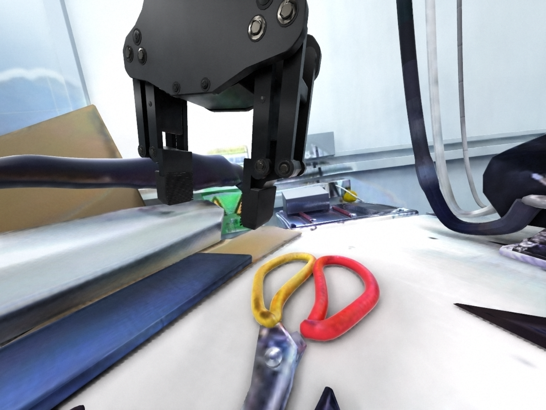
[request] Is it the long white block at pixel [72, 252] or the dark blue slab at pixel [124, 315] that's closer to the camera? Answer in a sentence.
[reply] Comparing the long white block at pixel [72, 252] and the dark blue slab at pixel [124, 315], the smaller distance from the camera belongs to the dark blue slab.
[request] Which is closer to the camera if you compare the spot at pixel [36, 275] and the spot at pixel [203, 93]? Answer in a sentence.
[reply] Measured from the camera, the closer of the spot at pixel [36, 275] and the spot at pixel [203, 93] is the spot at pixel [203, 93].
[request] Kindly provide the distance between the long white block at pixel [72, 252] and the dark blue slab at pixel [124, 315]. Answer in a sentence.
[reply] In the real scene, the long white block at pixel [72, 252] and the dark blue slab at pixel [124, 315] are separated by 12.3 cm, point to point.
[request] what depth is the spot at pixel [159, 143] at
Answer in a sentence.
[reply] The spot at pixel [159, 143] sits 8.7 cm from the camera.
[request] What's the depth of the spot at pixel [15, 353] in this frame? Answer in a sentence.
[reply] The distance from the camera to the spot at pixel [15, 353] is 10.7 cm.
